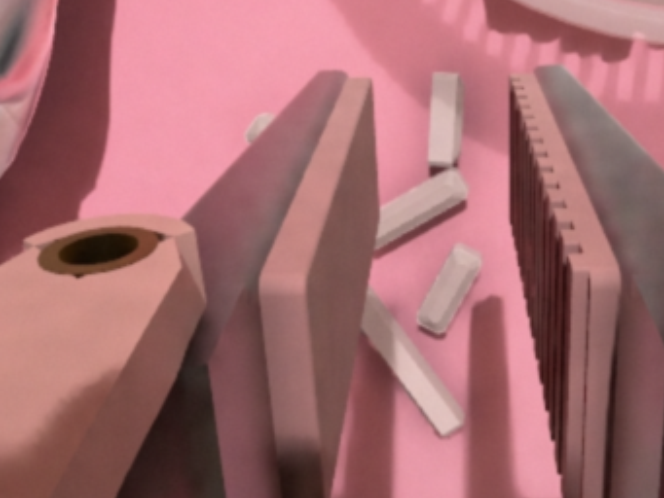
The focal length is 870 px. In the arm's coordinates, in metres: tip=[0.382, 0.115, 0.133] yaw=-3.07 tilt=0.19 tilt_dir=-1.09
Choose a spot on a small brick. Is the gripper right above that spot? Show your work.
Small brick: at (446, 102)
Going straight down, the gripper lands at: (474, 97)
Offset right in the picture ≈ -0.006 m
Offset up in the picture ≈ 0.000 m
Picture right, in the arm's axes = (cos(yaw), sin(yaw)) = (cos(-3.07), sin(-3.07)) = (-0.997, -0.072)
Picture up, in the arm's axes = (-sin(yaw), cos(yaw)) = (0.072, -0.997)
Move = offset right × picture right + offset up × picture up = -0.006 × (-0.997, -0.072) + 0.000 × (0.072, -0.997) = (0.006, 0.000) m
Target = tip + move = (0.382, 0.115) + (0.006, 0.000) = (0.388, 0.115) m
Length of the move = √(0.006² + 0.000²) = 0.006 m
Lined up (within 0.02 m)? 0.006 < 0.02, so yes
